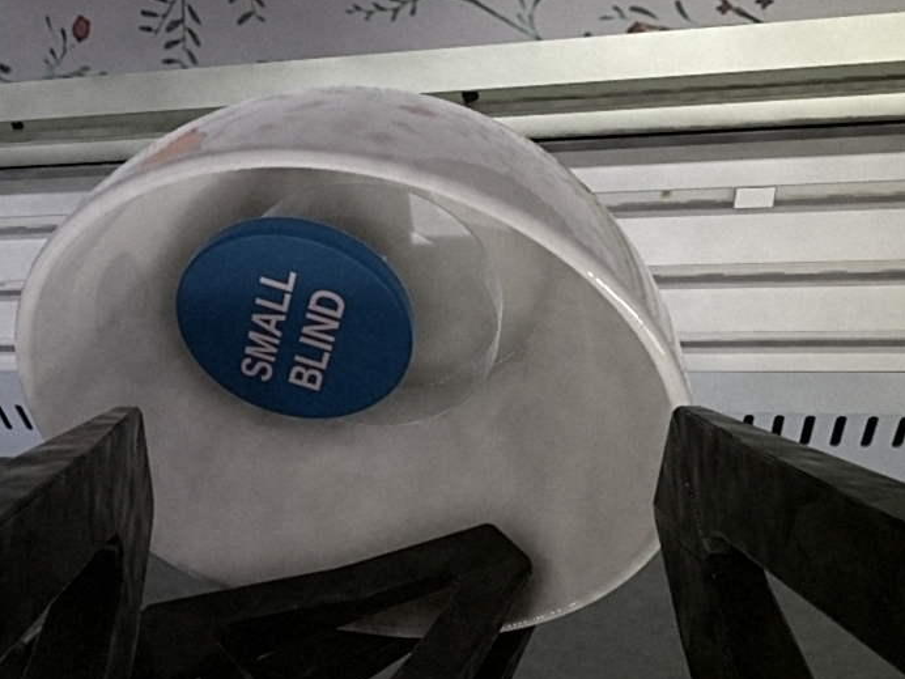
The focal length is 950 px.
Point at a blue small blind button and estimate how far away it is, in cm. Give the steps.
Pixel: (340, 351)
Edge pixels: (188, 263), (405, 371)
Apparent size = √((405 − 188)² + (371 − 263)²) = 242 px
True size ≈ 4.8 cm
Distance = focal length × true size / apparent size = 950 × 4.8 / 242 = 18.8 cm
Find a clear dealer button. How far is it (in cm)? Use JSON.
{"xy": [461, 267], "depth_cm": 18.0}
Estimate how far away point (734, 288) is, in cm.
32.7
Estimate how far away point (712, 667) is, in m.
0.09
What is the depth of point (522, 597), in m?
0.20
